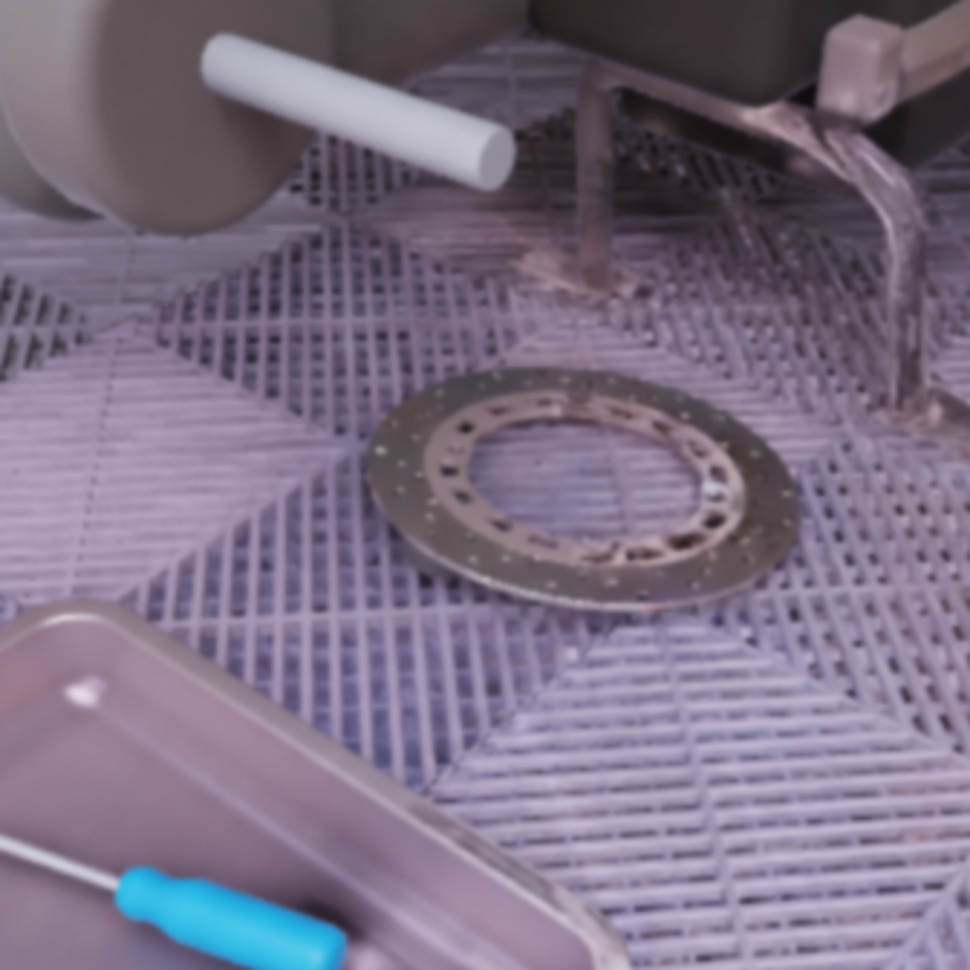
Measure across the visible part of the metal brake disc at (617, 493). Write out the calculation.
True size ≈ 22.7 cm
Opposite edges: (366, 452), (799, 524)
Size in the image = √((799 − 366)² + (524 − 452)²) = 439 px
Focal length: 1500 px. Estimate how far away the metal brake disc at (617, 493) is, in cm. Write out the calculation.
Depth = focal length × true size ÷ size in the image = 1500 × 22.7 ÷ 439 = 77.6 cm
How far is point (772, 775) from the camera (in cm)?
66.0
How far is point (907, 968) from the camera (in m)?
0.578
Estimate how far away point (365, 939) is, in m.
0.577
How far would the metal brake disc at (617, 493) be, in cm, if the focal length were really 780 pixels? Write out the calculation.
Depth = focal length × true size ÷ size in the image = 780 × 22.7 ÷ 439 = 40.3 cm
